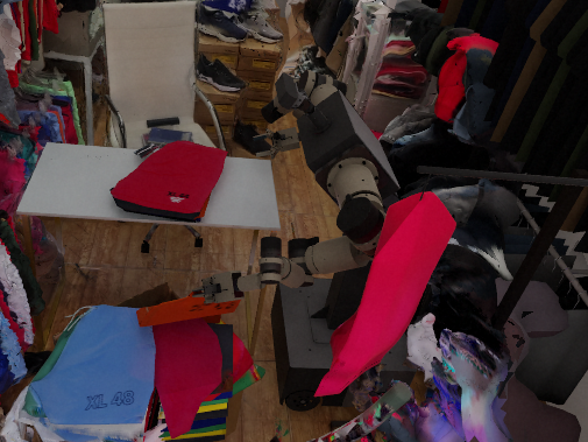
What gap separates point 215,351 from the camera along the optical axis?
1.821 meters

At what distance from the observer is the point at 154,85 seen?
9.305ft

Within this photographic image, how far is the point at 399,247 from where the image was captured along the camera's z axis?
1252 mm

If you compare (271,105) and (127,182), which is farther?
(271,105)

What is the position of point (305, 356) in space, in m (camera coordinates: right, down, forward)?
(0.044, 0.519, 2.199)

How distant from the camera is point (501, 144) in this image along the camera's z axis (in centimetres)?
216.2

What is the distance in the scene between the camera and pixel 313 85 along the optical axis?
2113 mm

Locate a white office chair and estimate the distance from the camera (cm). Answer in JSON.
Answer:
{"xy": [140, 75], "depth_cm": 276.8}

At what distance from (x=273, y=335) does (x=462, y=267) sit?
1014mm

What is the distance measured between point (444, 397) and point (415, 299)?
426 mm

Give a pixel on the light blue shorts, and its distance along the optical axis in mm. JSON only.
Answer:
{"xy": [111, 393], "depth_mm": 1620}

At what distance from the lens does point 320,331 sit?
2.298 m

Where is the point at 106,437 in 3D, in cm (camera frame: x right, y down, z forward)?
(-53.1, 61.3, 159.1)

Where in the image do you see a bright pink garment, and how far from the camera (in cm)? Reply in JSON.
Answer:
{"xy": [381, 302], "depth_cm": 134.2}

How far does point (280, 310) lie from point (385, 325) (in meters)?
1.049

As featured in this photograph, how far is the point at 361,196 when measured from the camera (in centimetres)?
155.9

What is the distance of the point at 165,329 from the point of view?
1.859 meters

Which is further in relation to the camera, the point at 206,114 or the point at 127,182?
the point at 206,114

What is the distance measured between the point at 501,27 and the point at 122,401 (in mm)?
2061

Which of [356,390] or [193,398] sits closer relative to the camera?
[193,398]
